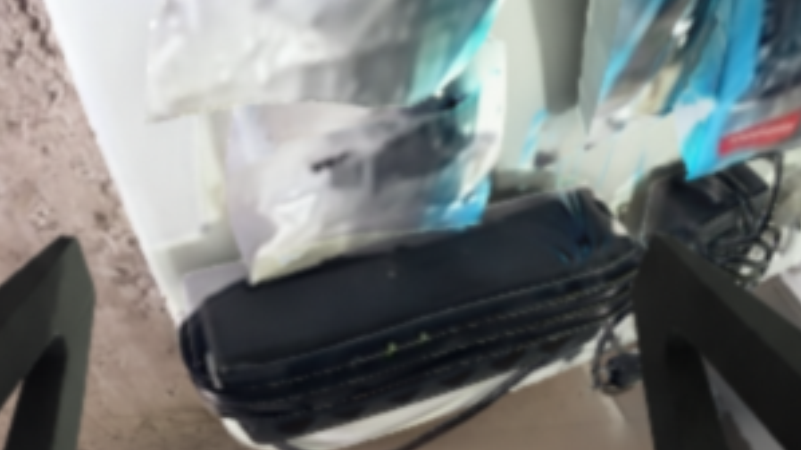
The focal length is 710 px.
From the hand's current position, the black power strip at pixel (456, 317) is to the right.
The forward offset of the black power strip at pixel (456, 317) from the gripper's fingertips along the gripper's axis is 3.4 inches.
